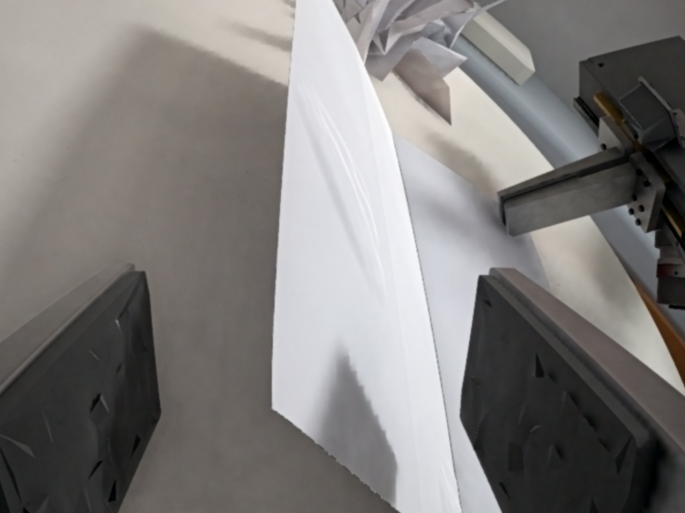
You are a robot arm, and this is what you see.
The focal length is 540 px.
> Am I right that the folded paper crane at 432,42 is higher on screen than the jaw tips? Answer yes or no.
Yes.
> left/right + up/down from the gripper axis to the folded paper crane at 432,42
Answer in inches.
Shift 3 inches right and 4 inches up.
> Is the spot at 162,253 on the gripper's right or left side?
It's left for the spot at 162,253.
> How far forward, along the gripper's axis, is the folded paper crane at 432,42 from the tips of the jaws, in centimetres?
30 centimetres or so.
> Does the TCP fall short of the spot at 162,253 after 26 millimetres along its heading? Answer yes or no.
yes
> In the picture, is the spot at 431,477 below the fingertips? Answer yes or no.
Yes.
